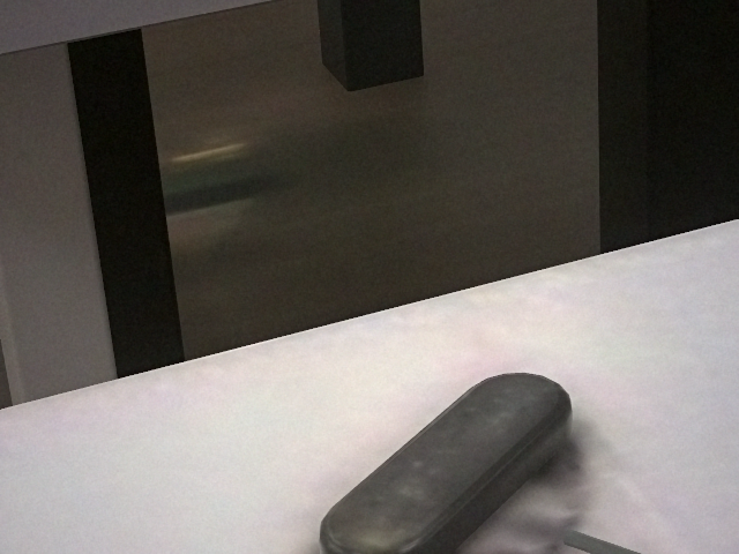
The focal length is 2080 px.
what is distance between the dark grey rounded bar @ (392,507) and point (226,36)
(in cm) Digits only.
204.6
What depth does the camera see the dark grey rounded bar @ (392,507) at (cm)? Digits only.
39.2
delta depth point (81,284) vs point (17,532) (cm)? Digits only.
40.1
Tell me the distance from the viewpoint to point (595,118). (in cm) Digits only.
215.6
